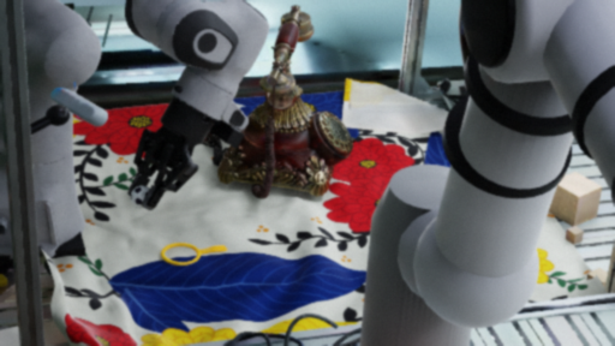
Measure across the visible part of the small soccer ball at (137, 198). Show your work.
Actual size ≈ 3.5 cm
Edge pixels: (135, 207), (141, 185)
Size in the image = √((141 − 135)² + (207 − 185)²) = 23 px
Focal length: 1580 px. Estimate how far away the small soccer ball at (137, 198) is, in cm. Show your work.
Distance = focal length × actual size ÷ size in the image = 1580 × 3.5 ÷ 23 = 240.4 cm
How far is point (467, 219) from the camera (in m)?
1.603
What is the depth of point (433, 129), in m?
2.818
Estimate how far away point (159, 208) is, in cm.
255.9
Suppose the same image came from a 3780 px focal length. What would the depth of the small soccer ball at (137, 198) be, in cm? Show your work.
Distance = focal length × actual size ÷ size in the image = 3780 × 3.5 ÷ 23 = 575.2 cm
